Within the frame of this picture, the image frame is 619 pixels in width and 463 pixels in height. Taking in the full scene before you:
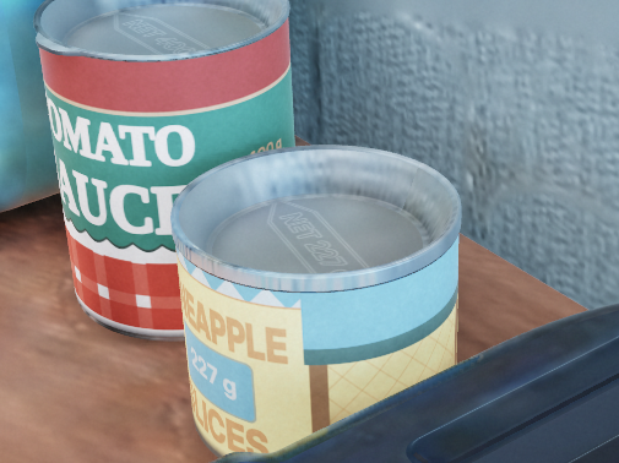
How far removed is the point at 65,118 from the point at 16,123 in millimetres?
55

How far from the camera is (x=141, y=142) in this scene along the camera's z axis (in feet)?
1.136

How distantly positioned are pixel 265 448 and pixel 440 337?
48 mm

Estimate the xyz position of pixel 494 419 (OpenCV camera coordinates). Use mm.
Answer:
(36, 37, 270)

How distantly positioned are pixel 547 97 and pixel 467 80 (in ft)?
0.110

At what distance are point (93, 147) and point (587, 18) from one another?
13.1 cm

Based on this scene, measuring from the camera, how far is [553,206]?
1.296ft

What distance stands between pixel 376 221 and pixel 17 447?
104 mm

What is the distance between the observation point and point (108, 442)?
0.340 meters

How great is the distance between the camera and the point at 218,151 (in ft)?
1.151

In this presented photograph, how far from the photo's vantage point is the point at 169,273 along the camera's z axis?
365 millimetres

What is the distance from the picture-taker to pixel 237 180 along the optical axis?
343 mm

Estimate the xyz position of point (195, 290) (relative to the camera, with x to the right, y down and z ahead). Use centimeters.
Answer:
(-2.6, 1.3, 31.1)

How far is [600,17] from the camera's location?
356mm

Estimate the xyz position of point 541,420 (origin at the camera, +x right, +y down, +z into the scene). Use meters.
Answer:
(0.045, 0.037, 0.270)

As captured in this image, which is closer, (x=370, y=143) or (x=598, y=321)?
(x=598, y=321)

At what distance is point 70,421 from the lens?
348 millimetres

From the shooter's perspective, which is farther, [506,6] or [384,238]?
[506,6]

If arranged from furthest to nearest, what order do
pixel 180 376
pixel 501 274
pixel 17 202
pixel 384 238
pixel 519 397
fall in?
pixel 17 202
pixel 501 274
pixel 180 376
pixel 384 238
pixel 519 397

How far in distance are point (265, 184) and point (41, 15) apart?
0.076 metres

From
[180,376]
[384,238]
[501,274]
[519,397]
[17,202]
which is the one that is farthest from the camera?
[17,202]

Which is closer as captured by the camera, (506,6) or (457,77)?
(506,6)

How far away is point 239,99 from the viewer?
13.69 inches
